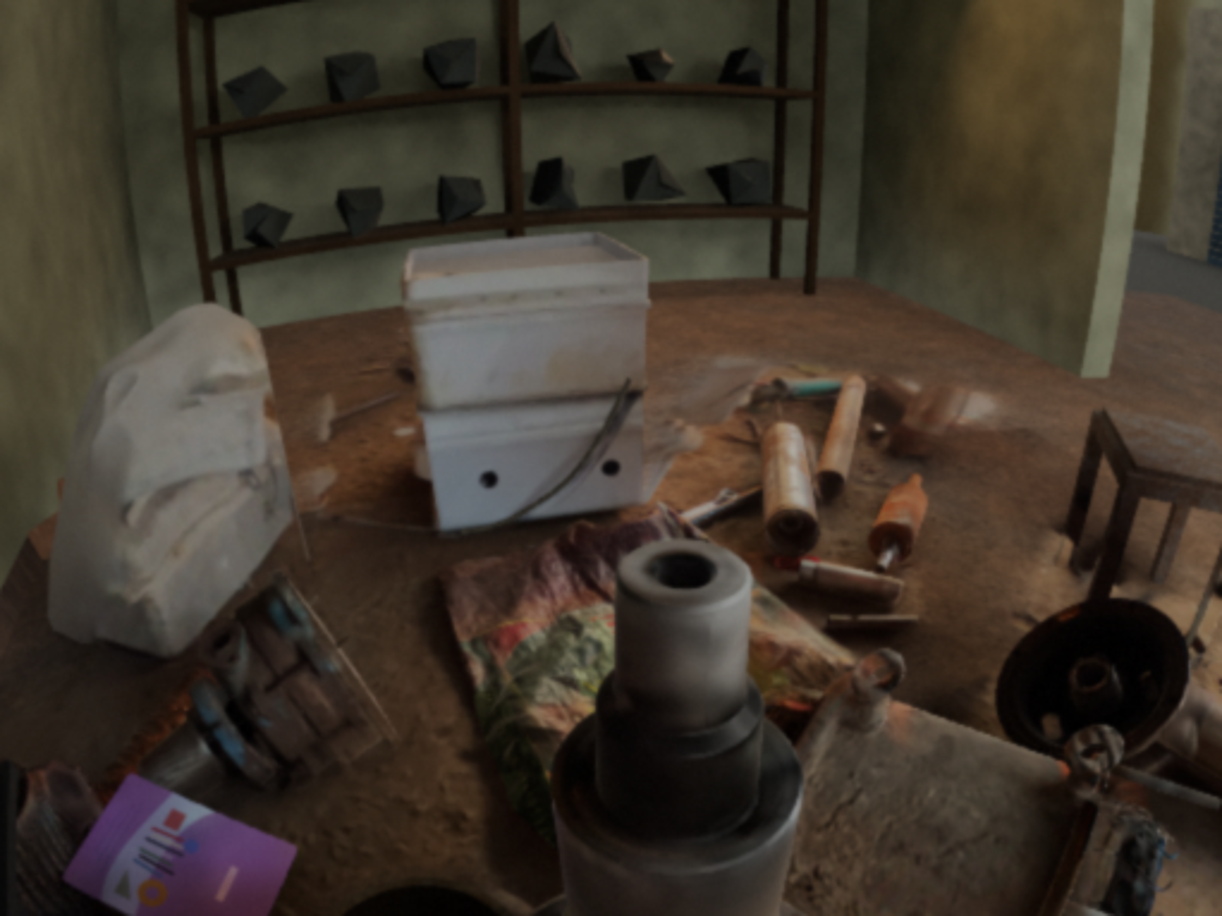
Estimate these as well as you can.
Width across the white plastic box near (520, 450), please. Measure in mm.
411 mm.
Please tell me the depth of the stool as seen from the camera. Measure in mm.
1060 mm.
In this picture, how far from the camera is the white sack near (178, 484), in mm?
1004 mm.
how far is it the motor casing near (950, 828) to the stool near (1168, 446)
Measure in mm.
875 mm.
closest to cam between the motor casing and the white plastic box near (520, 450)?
The motor casing.
